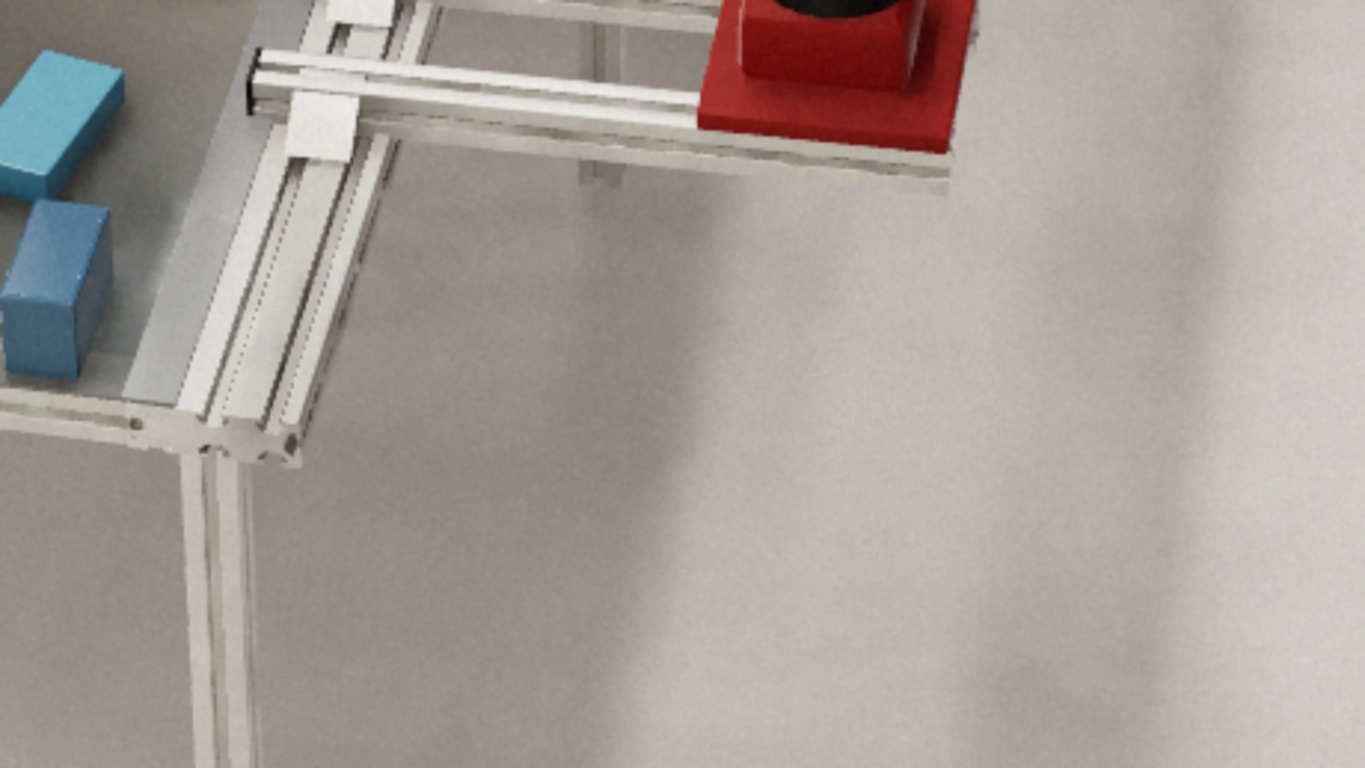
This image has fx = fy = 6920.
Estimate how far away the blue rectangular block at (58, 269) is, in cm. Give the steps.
Actual size ≈ 9.2 cm
Endpoints: (45, 376), (67, 201)
Apparent size = sqrt((67 - 45)^2 + (376 - 201)^2) = 176 px
Distance = focal length * actual size / apparent size = 6920 * 9.2 / 176 = 361.7 cm
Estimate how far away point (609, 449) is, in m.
4.578
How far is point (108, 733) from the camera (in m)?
4.376
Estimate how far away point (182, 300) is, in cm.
353.5
